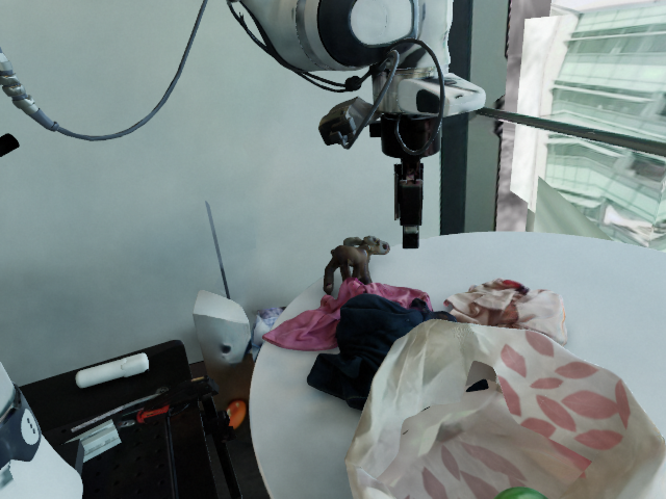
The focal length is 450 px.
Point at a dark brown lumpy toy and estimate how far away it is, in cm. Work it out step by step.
Position in the image: (369, 246)
Opposite edges: (331, 254), (370, 276)
Apparent span = √((370 − 331)² + (276 − 254)²) = 45 px
Physical span ≈ 10.1 cm
Distance = focal length × physical span / apparent span = 450 × 10.1 / 45 = 101.0 cm
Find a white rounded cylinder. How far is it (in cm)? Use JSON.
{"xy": [131, 369], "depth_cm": 72.9}
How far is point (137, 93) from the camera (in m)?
1.512
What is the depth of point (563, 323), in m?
0.750
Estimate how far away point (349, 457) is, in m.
0.513
